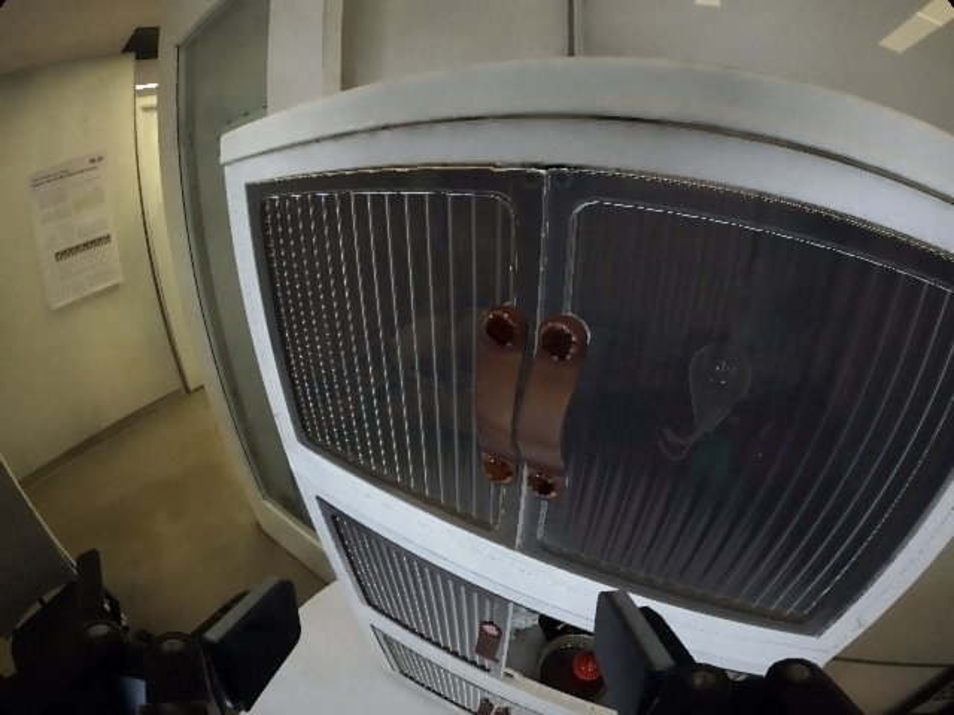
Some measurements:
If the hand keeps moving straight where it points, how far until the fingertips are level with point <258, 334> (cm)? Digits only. 16.4
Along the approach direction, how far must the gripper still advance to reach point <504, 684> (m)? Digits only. 0.253
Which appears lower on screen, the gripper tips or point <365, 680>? point <365, 680>
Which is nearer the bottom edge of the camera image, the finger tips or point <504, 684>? point <504, 684>
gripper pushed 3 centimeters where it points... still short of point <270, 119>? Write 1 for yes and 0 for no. 1
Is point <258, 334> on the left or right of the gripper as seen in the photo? left
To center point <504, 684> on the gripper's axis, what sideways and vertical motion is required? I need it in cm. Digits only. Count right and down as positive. [3.9, 27.0]
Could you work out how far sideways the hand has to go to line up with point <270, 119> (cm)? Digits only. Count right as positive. -10.4
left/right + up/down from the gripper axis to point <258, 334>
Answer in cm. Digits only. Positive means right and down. [-15.3, -9.8]
